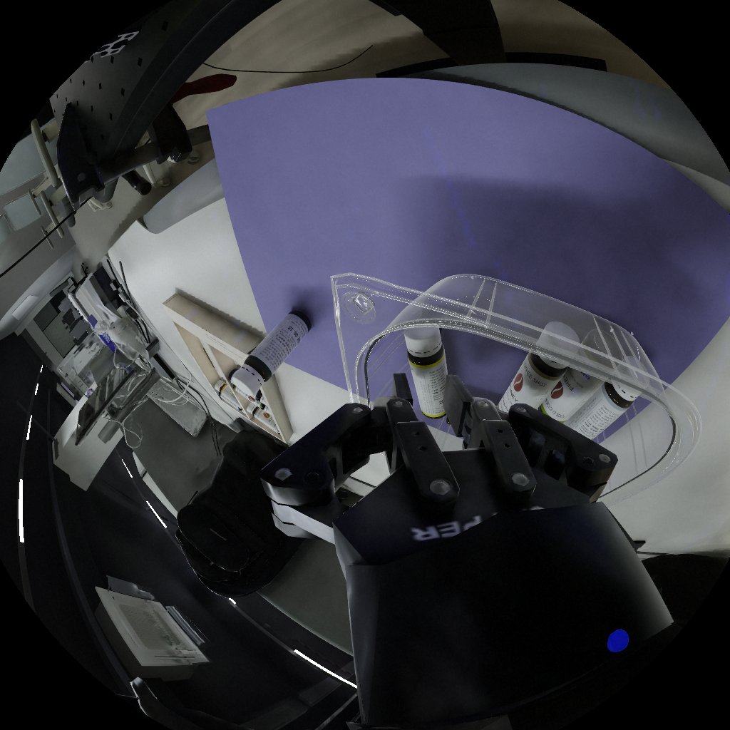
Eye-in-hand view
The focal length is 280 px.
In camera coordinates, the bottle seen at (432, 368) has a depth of 16.9 cm.
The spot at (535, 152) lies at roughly 7.6 cm from the camera.
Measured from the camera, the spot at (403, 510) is 7.2 cm away.
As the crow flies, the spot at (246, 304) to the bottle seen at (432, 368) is 20.0 cm.
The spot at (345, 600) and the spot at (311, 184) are 77.8 cm apart.
